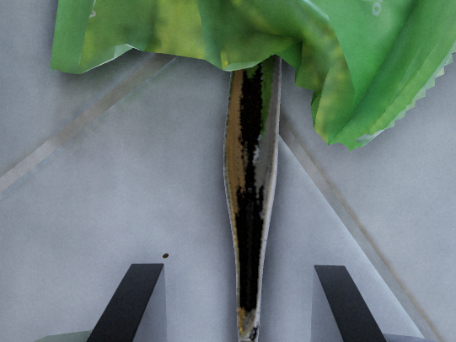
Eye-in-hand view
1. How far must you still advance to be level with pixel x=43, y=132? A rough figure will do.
2 centimetres.
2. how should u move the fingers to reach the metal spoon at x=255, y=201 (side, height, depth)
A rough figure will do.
0 centimetres right, then 2 centimetres up, then 2 centimetres forward.
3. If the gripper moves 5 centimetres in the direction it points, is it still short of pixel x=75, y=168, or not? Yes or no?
No.
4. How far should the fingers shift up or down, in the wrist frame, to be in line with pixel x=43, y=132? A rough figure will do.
4 centimetres up.
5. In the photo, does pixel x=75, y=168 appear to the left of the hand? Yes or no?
Yes.
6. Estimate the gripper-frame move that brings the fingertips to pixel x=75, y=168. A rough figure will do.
4 centimetres left, then 3 centimetres up, then 2 centimetres forward.
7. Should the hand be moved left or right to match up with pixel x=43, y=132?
Left.
